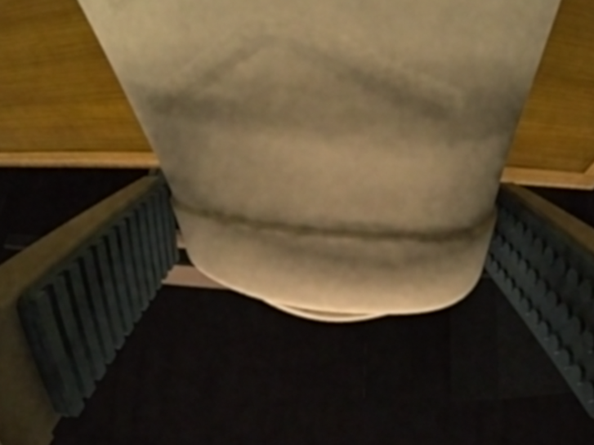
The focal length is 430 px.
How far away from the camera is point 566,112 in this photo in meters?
0.192

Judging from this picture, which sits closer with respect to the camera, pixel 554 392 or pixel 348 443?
pixel 554 392

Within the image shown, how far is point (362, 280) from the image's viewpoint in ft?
0.216

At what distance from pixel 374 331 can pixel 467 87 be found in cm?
153.1

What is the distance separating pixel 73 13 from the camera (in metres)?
0.159

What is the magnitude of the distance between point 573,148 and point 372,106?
229 mm

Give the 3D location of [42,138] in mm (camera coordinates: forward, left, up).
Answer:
(258, 177, 56)

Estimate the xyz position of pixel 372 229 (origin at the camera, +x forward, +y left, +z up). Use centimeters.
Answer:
(6.4, -1.1, -0.1)

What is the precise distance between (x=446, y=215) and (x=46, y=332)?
0.193 ft

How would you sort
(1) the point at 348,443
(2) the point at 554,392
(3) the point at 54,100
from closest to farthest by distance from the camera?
(3) the point at 54,100 → (2) the point at 554,392 → (1) the point at 348,443

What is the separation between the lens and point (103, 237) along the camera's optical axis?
0.209 ft

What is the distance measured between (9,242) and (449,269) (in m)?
1.498

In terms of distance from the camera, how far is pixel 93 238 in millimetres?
62

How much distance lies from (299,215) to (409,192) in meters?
0.017

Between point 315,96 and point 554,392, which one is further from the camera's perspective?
point 554,392

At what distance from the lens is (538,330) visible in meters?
0.066

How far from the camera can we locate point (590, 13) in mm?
132

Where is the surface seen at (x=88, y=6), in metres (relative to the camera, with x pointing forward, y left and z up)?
(0.063, 0.037, 0.037)

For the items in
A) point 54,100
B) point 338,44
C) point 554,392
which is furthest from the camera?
point 554,392

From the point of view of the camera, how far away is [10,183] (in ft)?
4.015

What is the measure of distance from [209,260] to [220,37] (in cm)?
4.0

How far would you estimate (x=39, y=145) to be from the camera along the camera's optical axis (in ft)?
0.877

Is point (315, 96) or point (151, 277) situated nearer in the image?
point (315, 96)
